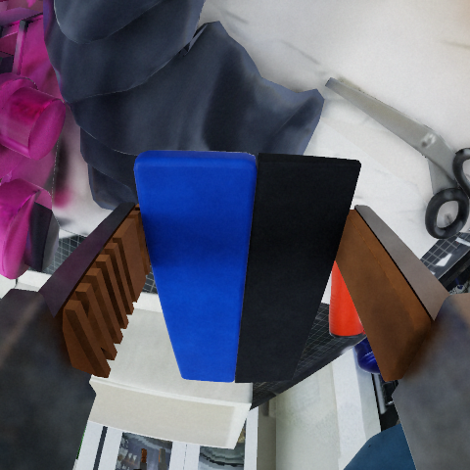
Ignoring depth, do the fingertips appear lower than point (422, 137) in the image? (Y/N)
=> Y
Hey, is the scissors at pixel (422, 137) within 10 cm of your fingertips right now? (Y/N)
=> N
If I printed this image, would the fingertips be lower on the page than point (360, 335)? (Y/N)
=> N
